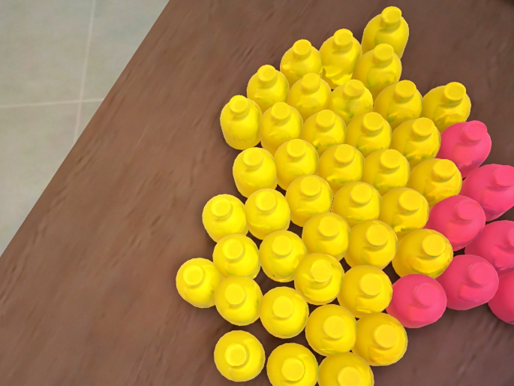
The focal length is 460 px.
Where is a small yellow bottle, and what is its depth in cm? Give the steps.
Location: (385, 338)
Edge pixels: (375, 365), (386, 313)
Span in pixels = sqrt((386 - 375)^2 + (365 - 313)^2) = 53 px
Physical span: about 2.8 cm
Depth = focal length * physical span / span in pixels = 460 * 2.8 / 53 = 24.3 cm
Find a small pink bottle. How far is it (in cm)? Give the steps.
Location: (474, 282)
Edge pixels: (456, 255), (479, 305)
Span in pixels = sqrt((479 - 456)^2 + (305 - 255)^2) = 55 px
Physical span: about 2.8 cm
Depth = focal length * physical span / span in pixels = 460 * 2.8 / 55 = 23.4 cm
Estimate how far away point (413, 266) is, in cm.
25.0
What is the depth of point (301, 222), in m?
0.285
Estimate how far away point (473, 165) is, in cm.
26.5
